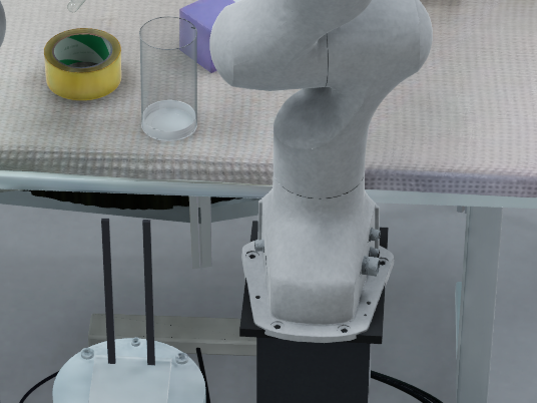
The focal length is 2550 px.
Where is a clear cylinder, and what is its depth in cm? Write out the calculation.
Location: (163, 42)
Opposite edges: (168, 16), (168, 141)
Apparent size = 141 - 16 = 125 px
True size: about 16.5 cm
Distance from the camera = focal length * true size / apparent size = 2550 * 16.5 / 125 = 336.6 cm
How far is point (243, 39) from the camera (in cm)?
289.9
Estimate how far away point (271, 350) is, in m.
3.173
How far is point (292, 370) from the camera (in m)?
3.190
